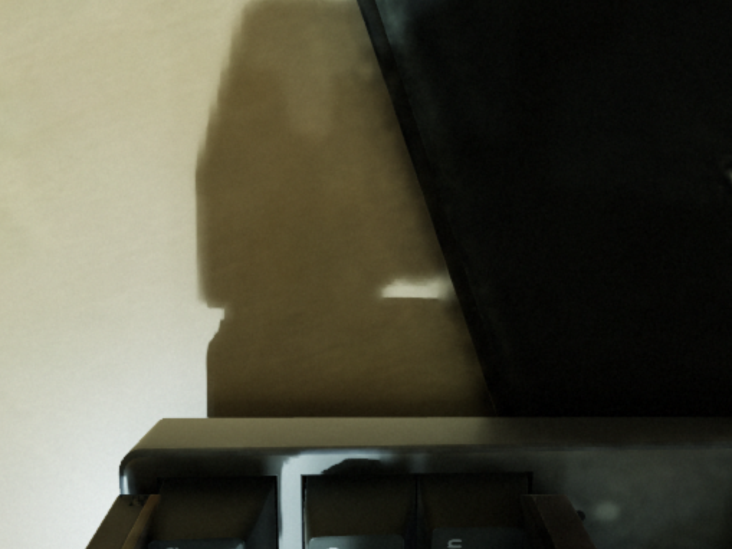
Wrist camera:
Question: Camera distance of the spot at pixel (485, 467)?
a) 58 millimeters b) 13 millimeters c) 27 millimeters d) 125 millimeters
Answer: d

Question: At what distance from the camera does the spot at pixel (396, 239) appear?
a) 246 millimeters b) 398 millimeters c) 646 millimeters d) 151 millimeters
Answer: d

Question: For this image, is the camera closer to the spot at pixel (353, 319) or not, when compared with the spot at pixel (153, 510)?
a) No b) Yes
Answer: a

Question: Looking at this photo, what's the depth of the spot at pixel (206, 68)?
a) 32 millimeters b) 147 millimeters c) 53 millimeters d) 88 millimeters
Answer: b

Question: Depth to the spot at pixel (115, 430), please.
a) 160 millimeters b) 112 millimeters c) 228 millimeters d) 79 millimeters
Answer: a

